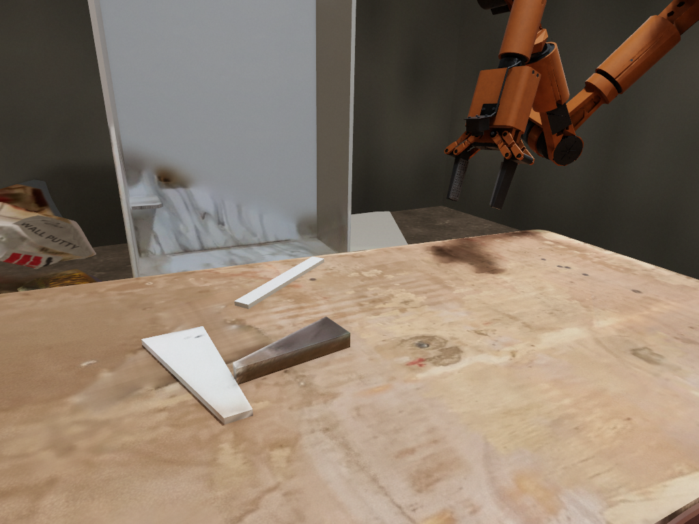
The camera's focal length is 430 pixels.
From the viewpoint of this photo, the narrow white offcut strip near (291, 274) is 2.0 feet away.
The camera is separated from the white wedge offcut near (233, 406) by 1.1 feet.
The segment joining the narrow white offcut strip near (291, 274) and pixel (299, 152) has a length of 5.4 feet.
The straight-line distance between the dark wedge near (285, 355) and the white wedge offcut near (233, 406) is 0.2 feet.
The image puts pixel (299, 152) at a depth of 7.0 feet.
